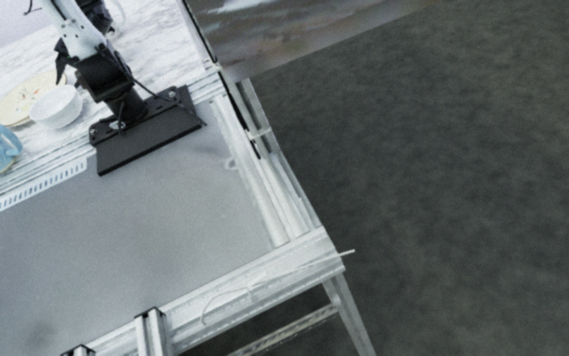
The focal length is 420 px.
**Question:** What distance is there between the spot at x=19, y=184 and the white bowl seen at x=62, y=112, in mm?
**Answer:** 169

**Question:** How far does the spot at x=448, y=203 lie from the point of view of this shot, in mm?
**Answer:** 1392

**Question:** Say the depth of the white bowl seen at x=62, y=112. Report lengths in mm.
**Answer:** 874

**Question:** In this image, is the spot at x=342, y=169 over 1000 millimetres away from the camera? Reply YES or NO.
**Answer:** YES.

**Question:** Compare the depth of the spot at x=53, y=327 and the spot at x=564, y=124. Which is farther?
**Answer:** spot at x=564, y=124

